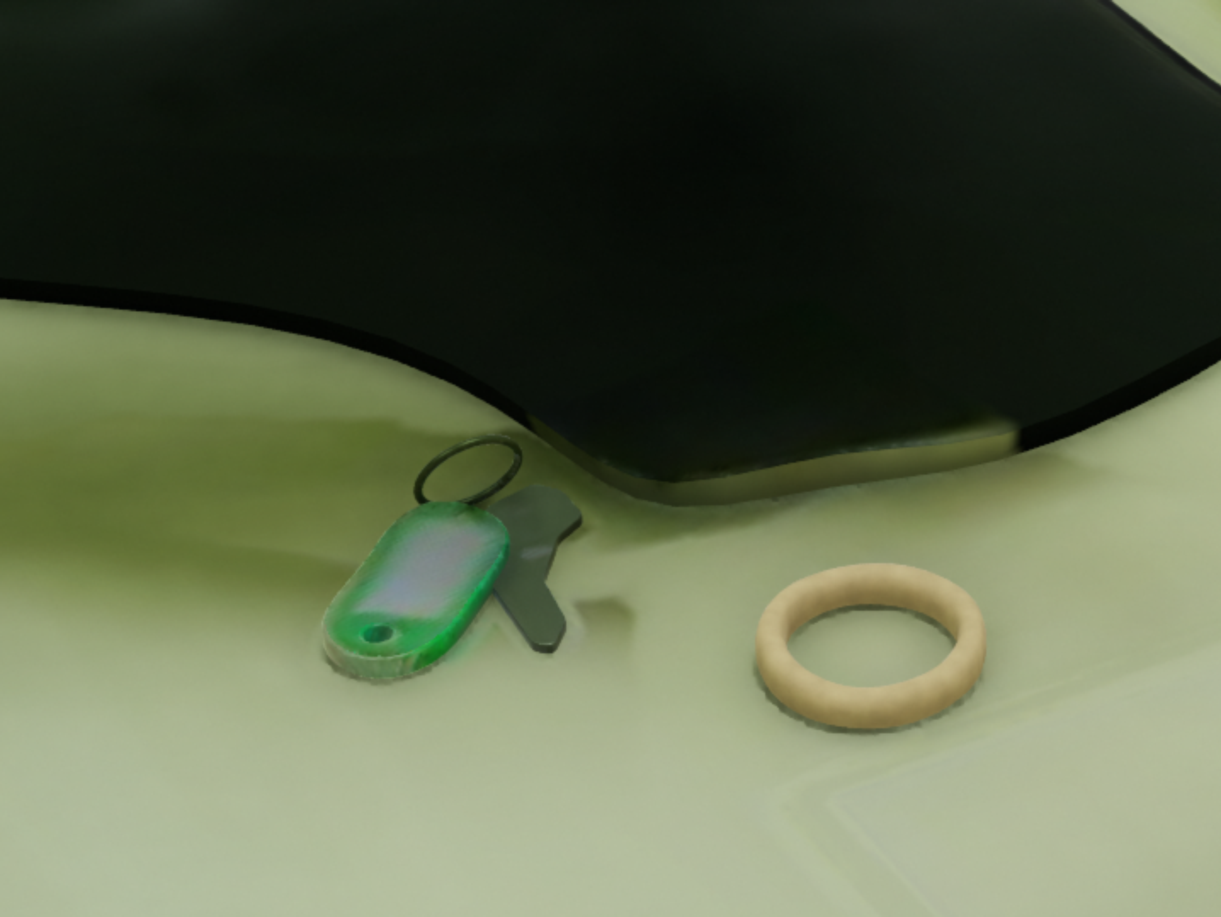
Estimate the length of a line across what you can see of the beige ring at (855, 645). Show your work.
Actual span ≈ 3.7 cm
Edges: (755, 645), (985, 645)
Span in the image = 985 − 755 = 230 px
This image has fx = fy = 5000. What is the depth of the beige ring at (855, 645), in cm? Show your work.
Depth = focal length × actual span ÷ span in the image = 5000 × 3.7 ÷ 230 = 80.4 cm
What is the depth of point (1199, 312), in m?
0.89
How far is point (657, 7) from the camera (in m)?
0.95
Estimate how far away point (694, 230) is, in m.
0.90
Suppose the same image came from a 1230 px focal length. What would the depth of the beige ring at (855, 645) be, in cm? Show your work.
Depth = focal length × actual span ÷ span in the image = 1230 × 3.7 ÷ 230 = 19.8 cm
